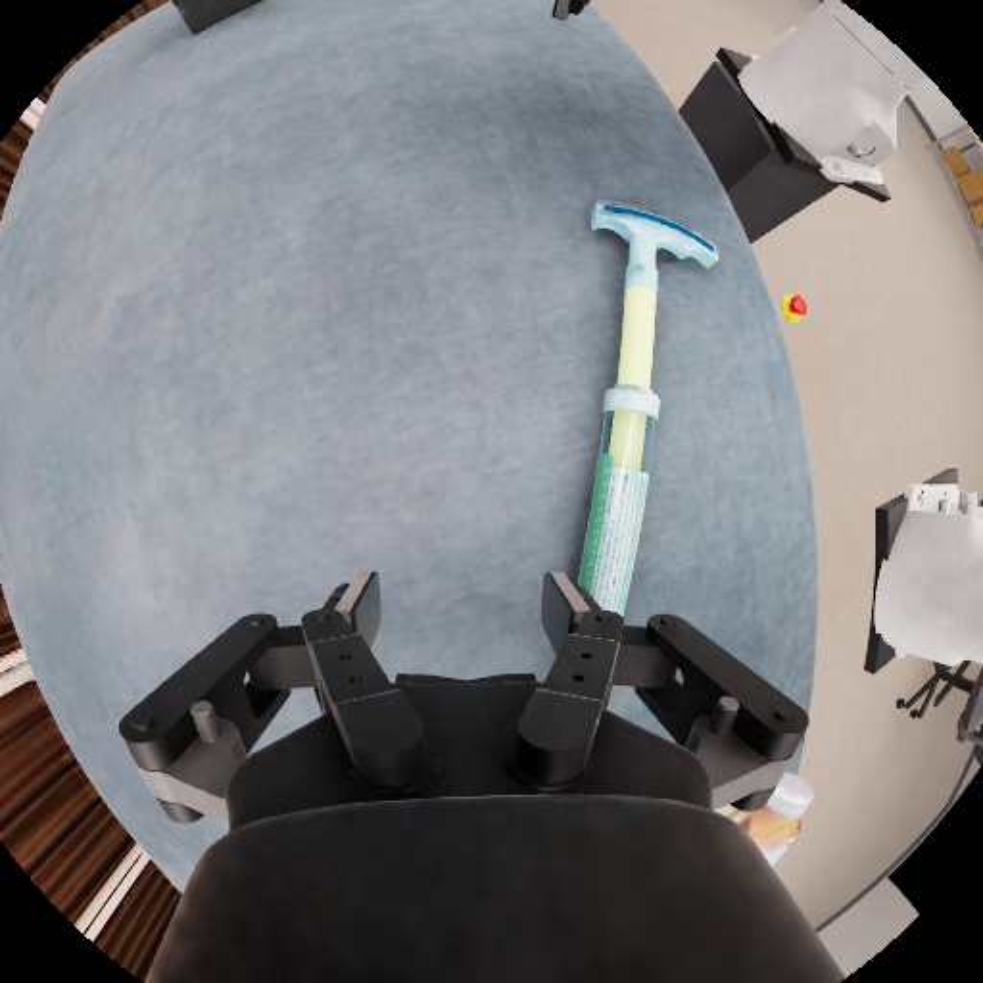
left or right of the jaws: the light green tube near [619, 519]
Right.

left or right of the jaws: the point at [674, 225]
Right.

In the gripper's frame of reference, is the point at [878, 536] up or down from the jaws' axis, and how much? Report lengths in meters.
Down 0.019 meters.

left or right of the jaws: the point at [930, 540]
Right.

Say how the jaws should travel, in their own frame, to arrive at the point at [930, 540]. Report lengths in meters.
Right 0.394 meters / down 0.013 meters / forward 0.027 meters.

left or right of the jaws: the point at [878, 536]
Right.

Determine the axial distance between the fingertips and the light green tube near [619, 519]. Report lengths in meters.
0.046 meters.

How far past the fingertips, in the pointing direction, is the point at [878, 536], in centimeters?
7.4 centimeters.

